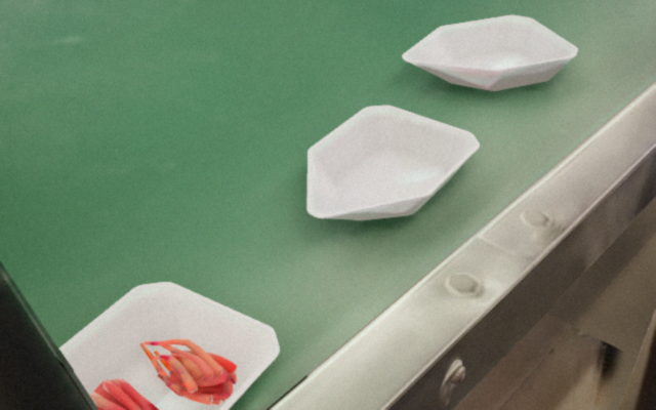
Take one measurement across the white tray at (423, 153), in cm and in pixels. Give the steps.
Actual size ~ 9.3 cm
Edges: (307, 161), (463, 164)
Size in pixels = sqrt((463 - 307)**2 + (164 - 161)**2) = 156 px
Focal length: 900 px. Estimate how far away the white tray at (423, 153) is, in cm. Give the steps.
Depth = focal length * actual size / size in pixels = 900 * 9.3 / 156 = 53.7 cm
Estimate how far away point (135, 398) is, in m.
0.391
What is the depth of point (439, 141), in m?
0.577
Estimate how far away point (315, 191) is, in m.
0.512
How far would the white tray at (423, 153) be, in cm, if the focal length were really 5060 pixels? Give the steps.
Depth = focal length * actual size / size in pixels = 5060 * 9.3 / 156 = 301.7 cm
